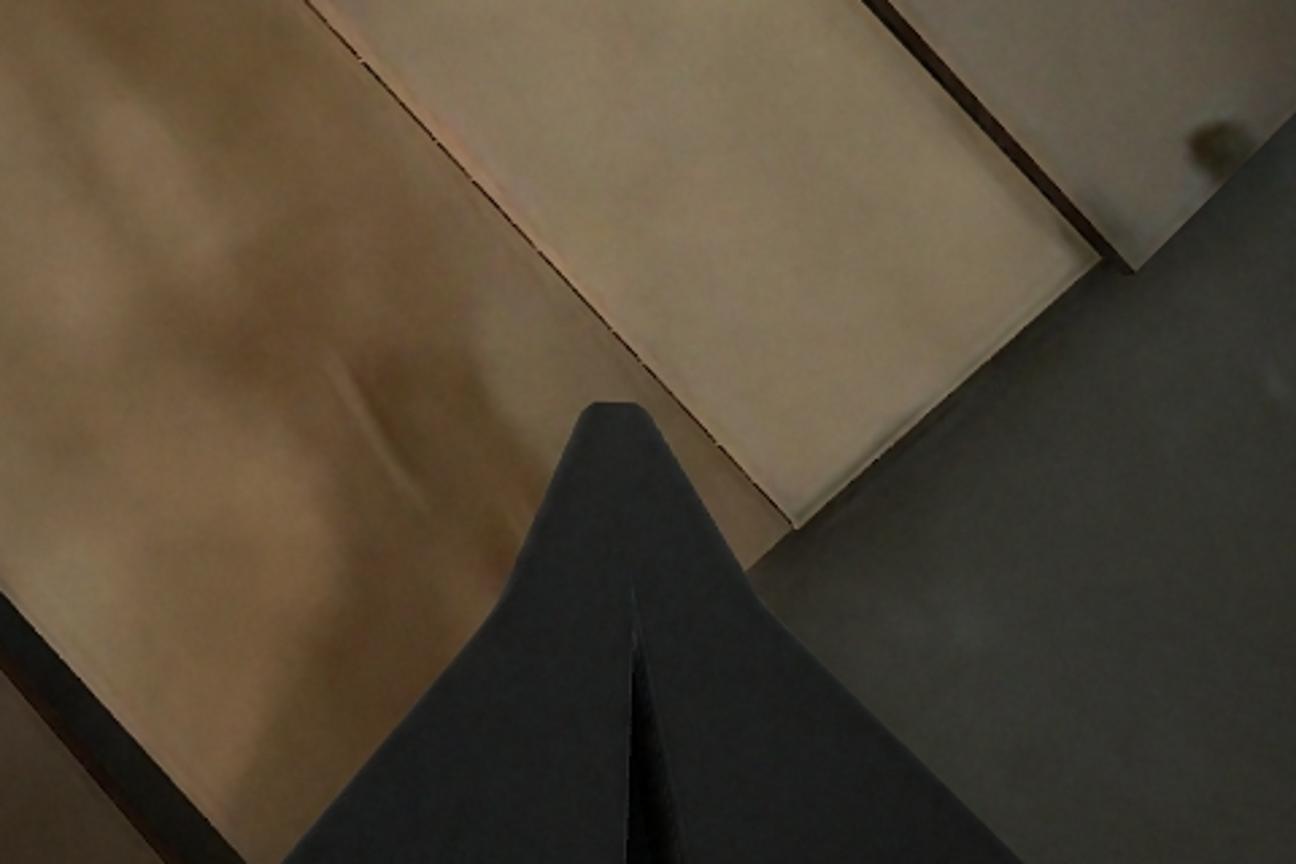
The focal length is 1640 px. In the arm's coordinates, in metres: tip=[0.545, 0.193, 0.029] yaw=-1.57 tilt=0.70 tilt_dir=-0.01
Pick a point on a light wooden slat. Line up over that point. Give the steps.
Light wooden slat: pixel (711, 241)
Where the gripper would land: (588, 418)
Offset right in the image: about 0.016 m
Offset up in the image: about 0.023 m
Image right, in the arm's axes = (cos(yaw), sin(yaw)) = (cos(-1.57), sin(-1.57)) = (0.001, -1.000)
Image up, in the arm's axes = (-sin(yaw), cos(yaw)) = (1.000, 0.001)
Move = offset right * image right + offset up * image up = 0.016 * (0.001, -1.000) + 0.023 * (1.000, 0.001) = (0.023, -0.016) m
Target = tip + move = (0.545, 0.193) + (0.023, -0.016) = (0.568, 0.177) m
Distance to move = sqrt(0.023^2 + (-0.016)^2) = 0.028 m
Already lined up (within 0.02 m)? 0.028 >= 0.02, so no
